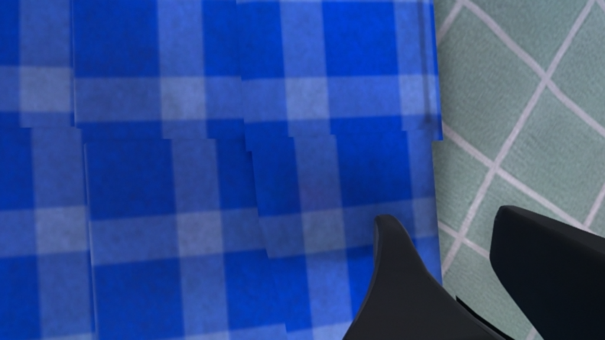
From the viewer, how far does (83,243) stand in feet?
0.365

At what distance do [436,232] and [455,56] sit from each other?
68 mm

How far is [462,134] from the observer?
0.452 ft

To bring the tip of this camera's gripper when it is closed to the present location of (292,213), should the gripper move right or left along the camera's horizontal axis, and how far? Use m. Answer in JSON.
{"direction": "left", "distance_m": 0.048}

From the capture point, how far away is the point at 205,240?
0.117 metres

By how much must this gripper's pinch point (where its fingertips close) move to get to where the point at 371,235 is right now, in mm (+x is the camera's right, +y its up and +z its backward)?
(-21, -2, -9)

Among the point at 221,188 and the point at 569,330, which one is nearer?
the point at 569,330

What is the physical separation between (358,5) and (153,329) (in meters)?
0.127

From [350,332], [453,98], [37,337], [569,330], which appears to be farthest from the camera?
[453,98]

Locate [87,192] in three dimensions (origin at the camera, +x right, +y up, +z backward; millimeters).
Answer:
(-67, -7, -112)

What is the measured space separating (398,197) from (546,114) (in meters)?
0.074

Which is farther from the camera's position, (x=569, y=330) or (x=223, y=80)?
(x=223, y=80)

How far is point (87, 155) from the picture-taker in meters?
0.112

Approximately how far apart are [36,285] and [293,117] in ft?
0.311

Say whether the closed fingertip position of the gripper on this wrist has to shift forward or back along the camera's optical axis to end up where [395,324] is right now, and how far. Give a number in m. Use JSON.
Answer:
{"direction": "back", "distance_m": 0.062}

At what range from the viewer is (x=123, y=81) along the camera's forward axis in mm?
114

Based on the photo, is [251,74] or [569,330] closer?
[569,330]

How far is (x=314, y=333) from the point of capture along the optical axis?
0.122m

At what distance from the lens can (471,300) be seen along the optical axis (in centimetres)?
13.7

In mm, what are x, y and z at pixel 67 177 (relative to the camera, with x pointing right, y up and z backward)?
(-73, -2, -111)

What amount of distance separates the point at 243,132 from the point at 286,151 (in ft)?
0.051

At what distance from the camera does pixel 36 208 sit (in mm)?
109

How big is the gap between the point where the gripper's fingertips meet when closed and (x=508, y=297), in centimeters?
5.2

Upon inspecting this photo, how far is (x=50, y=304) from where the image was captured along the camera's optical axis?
10.9 centimetres

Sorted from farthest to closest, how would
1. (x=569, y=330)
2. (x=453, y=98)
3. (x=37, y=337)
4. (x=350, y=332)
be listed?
(x=453, y=98), (x=37, y=337), (x=569, y=330), (x=350, y=332)

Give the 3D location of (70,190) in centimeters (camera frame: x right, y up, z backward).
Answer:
(-7.2, -0.7, -11.1)

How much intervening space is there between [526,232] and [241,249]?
8.4 centimetres
